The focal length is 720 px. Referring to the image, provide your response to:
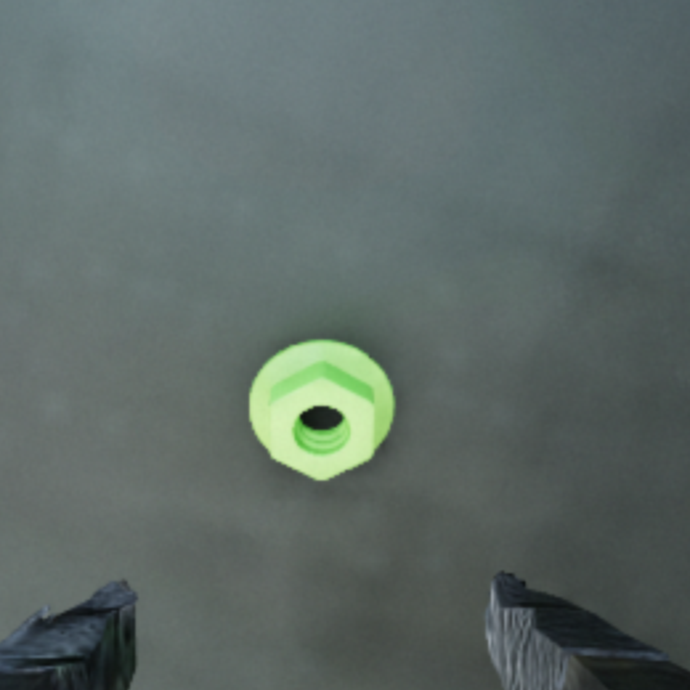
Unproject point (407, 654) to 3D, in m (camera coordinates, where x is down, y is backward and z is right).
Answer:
(0.093, -0.208, 0.018)

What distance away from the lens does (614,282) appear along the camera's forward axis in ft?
0.55

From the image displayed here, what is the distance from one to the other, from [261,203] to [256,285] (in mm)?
18

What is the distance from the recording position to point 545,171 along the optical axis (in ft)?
0.51

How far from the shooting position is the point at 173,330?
0.545ft

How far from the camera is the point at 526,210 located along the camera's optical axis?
15.9 centimetres

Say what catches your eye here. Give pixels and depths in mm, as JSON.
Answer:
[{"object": "green hexagonal ring", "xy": [319, 452], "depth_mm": 166}]

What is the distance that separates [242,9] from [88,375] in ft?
0.29

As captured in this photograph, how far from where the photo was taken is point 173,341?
0.549 feet

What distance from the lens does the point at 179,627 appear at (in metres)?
0.20

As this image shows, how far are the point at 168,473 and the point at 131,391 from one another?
2.5 centimetres

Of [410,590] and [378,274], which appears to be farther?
[410,590]

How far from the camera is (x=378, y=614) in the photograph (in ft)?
0.66

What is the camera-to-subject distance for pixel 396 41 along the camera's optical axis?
14.6 cm

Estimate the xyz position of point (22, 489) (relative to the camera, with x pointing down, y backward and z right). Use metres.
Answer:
(0.038, -0.181, -0.085)
